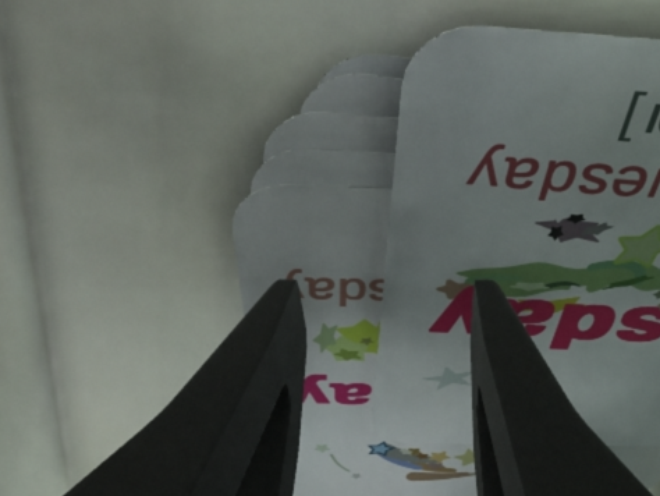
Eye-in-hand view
Depth-wise, along the approach, the spot at (596, 186) lies in front of the fingers by 1.4 cm.
Measured sideways from the fingers, the position of the spot at (117, 201) is 4.9 cm to the left.
The camera is separated from the spot at (117, 201) by 12.3 cm.
The lateral correction needed for the spot at (596, 186) is to the right.
